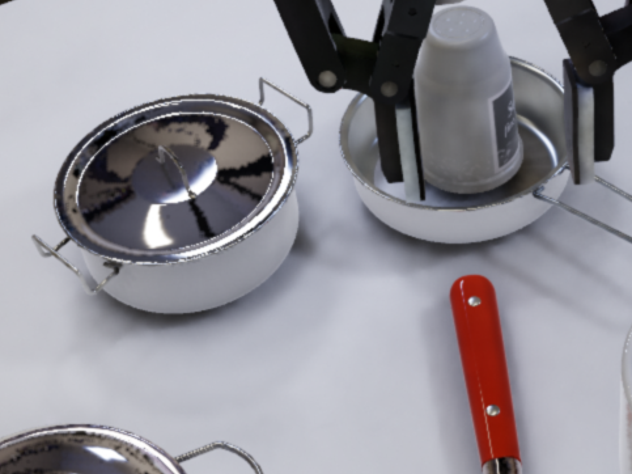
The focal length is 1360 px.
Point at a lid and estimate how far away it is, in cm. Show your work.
Pixel: (157, 178)
Edge pixels: (56, 218), (291, 139)
Span in pixels = sqrt((291 - 56)^2 + (218 - 139)^2) = 248 px
Real span: about 9.9 cm
Distance = focal length * real span / span in pixels = 1360 * 9.9 / 248 = 54.3 cm
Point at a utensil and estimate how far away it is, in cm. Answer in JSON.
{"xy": [475, 317], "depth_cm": 50.5}
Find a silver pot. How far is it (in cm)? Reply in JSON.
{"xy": [178, 288], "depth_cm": 52.8}
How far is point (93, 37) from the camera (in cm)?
69.3
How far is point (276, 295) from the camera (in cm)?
54.6
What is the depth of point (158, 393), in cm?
51.8
